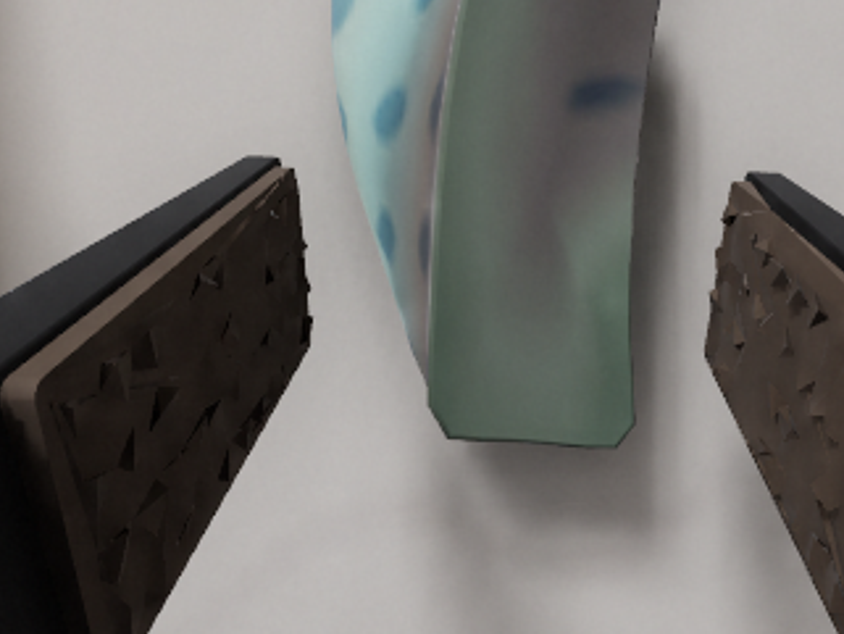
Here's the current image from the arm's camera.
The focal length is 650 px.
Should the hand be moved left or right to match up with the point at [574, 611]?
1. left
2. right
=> 2
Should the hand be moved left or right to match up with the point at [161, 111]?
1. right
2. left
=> 2
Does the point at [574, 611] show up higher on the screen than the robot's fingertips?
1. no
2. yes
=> 1
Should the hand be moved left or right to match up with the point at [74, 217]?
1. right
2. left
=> 2
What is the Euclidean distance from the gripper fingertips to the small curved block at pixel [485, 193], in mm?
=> 12 millimeters.
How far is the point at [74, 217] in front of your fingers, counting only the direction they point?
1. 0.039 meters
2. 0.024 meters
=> 1
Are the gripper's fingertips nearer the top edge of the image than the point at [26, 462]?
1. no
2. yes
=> 2
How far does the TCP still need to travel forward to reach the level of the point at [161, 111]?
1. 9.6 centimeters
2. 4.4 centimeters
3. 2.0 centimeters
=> 2
